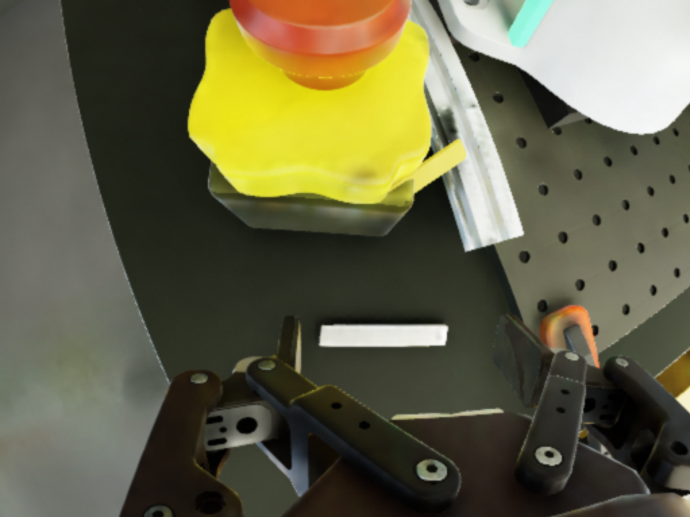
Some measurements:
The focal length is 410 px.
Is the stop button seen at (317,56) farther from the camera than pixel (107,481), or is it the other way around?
pixel (107,481)
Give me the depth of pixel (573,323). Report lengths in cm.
17.1
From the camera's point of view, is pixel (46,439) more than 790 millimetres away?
yes
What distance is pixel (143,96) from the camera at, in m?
0.186
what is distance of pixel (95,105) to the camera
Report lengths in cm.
18.4
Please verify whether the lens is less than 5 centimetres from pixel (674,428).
no
